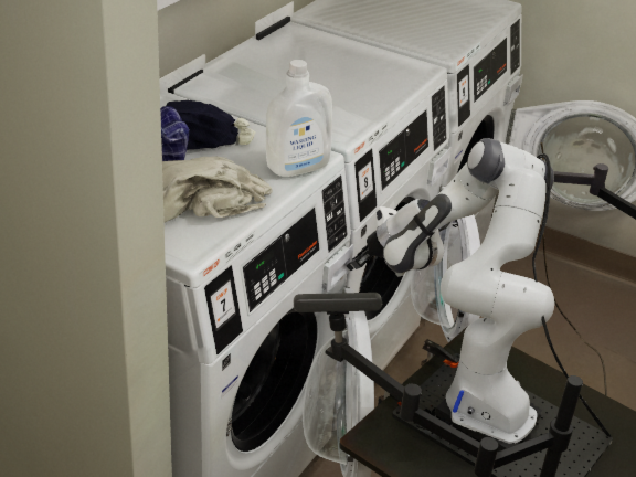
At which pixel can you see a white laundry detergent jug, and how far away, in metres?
[296,155], 2.493 metres

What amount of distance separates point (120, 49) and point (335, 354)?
0.73 metres

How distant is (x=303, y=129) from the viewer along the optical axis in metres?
2.46

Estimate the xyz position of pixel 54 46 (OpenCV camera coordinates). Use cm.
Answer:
(-46.1, -33.5, 169.7)

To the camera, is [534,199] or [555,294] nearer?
[534,199]

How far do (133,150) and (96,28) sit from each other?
261 mm

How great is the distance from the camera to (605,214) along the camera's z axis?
409.7 cm

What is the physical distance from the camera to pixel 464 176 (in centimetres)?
240.1

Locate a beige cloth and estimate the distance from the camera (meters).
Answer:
[233,184], 2.388 meters

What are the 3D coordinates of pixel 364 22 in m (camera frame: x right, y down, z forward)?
(0.167, -0.767, 3.420)

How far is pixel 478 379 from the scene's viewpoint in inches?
88.35

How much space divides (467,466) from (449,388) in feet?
0.66

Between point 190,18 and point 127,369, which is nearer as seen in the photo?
point 127,369

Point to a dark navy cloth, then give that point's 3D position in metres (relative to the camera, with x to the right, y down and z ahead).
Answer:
(204, 128), at (-0.302, -0.294, 2.582)

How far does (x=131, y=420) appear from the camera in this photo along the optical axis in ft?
7.03

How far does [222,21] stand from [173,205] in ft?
4.32

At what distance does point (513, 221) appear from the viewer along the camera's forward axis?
7.046 ft

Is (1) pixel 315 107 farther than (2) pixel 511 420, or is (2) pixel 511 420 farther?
(1) pixel 315 107

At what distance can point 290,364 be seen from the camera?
2.95 meters

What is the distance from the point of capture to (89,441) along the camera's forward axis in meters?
2.27
